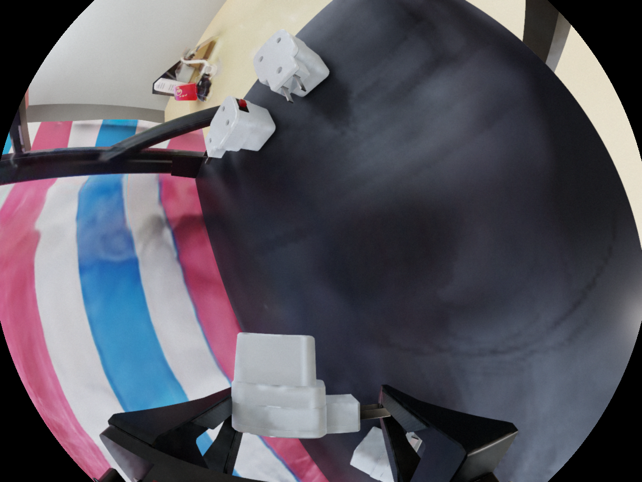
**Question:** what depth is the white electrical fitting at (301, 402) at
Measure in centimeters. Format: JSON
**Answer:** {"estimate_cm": 8}

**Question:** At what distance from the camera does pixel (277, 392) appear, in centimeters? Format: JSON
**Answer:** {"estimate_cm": 8}

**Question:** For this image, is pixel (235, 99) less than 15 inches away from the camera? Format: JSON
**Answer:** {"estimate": true}

